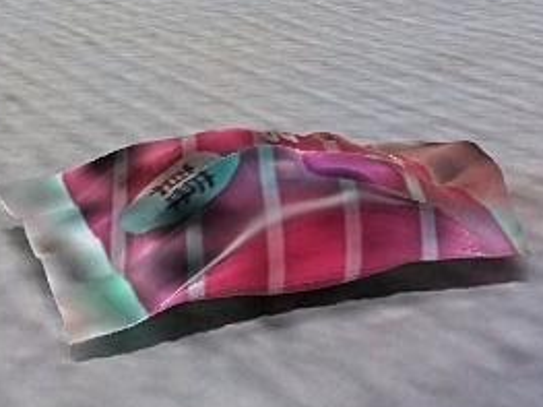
(1) Compute the depth of point (205, 162) in camera coordinates.
Options: 0.222 m | 0.103 m | 0.151 m
Solution: 0.151 m
(2) Distance between point (374, 323) and the small red candy packet at (292, 209) please
Solution: 0.015 m
(3) Tell me how far into the scene the small red candy packet at (292, 209) sits, measured from the camera.
Options: 0.081 m | 0.139 m
Solution: 0.139 m
